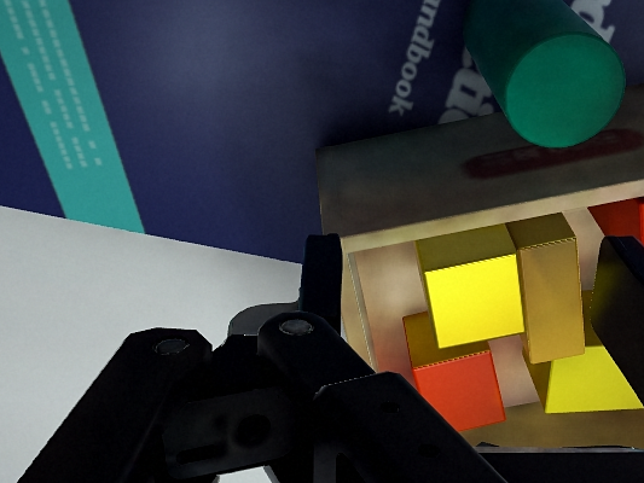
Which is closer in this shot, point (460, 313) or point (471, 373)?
point (460, 313)

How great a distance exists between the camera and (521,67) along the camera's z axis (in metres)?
0.194

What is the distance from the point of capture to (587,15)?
0.247 metres

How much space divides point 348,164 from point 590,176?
74mm

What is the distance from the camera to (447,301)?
237 millimetres

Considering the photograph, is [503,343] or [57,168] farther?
[503,343]

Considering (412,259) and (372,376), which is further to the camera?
(412,259)

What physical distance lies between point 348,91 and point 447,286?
71 millimetres

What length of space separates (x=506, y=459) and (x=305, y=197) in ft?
0.602

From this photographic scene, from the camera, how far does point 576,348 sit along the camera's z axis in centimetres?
25.4

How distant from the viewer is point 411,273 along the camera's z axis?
0.951 ft

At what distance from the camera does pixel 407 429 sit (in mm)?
94

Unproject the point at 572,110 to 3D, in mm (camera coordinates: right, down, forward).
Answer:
(62, -32, 200)

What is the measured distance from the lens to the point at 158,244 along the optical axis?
1.089 feet

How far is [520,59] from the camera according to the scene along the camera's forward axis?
0.193 metres

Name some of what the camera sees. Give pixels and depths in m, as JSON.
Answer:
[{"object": "green cylinder block", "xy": [535, 39], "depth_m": 0.193}]

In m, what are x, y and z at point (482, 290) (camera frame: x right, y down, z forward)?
(0.047, 0.014, 0.236)

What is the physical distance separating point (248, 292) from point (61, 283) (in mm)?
78
